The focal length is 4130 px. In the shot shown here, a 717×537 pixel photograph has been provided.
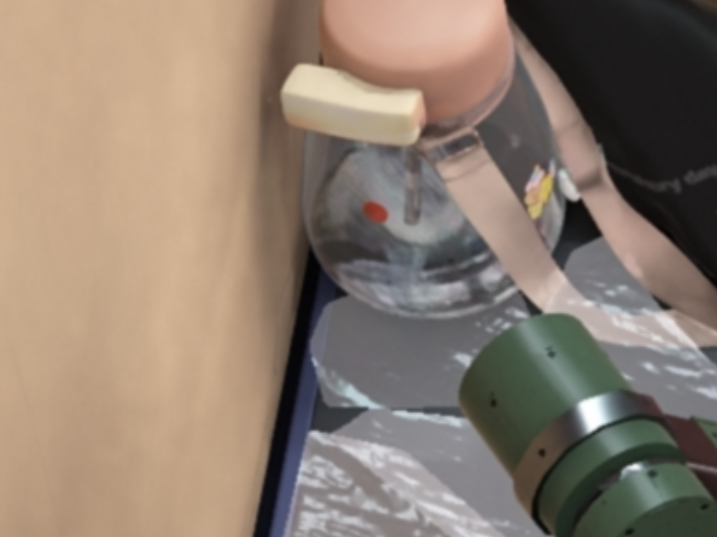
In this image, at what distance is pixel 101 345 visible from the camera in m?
1.580

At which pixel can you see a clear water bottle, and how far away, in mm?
[409, 105], 1851 mm

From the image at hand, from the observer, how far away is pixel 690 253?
1.973 metres

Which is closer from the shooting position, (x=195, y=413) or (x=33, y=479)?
(x=33, y=479)

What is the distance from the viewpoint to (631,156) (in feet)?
6.478

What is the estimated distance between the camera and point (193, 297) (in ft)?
5.741

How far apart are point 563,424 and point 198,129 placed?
35.2cm

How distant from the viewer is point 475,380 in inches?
57.62

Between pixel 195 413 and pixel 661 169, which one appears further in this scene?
pixel 661 169

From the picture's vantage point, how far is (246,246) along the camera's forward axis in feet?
6.108

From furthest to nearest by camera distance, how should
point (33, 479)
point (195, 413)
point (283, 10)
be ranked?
point (283, 10), point (195, 413), point (33, 479)

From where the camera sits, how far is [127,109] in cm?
159.5

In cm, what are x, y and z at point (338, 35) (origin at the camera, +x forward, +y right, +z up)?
(186.1, -0.9, 10.5)

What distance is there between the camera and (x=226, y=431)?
184.6cm

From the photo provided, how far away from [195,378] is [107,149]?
8.76 inches

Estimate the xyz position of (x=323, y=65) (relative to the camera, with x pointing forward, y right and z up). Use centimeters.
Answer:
(189.5, -1.6, 9.3)

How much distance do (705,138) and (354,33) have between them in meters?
0.203

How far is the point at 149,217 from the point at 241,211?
0.195 m
